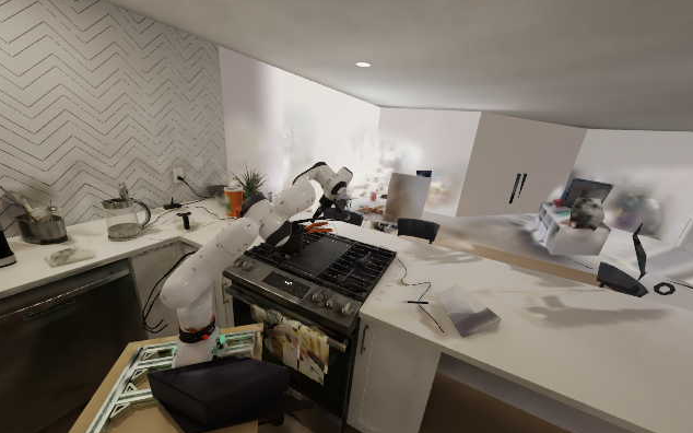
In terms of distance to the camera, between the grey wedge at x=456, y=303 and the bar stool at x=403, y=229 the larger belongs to the bar stool.
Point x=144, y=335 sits 5 feet from the camera.
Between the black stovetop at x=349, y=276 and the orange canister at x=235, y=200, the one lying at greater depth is the orange canister.
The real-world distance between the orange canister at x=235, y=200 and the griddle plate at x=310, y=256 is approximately 3 feet.
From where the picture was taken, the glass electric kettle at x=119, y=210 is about 5 feet away.
